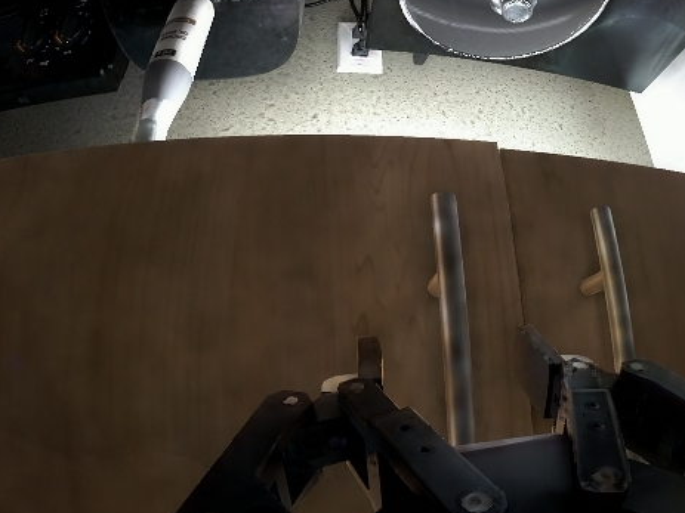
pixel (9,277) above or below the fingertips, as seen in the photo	above
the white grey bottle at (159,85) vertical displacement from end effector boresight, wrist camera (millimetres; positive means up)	161
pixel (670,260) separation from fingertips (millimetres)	184
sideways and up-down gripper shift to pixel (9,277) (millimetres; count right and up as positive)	(-241, 25)
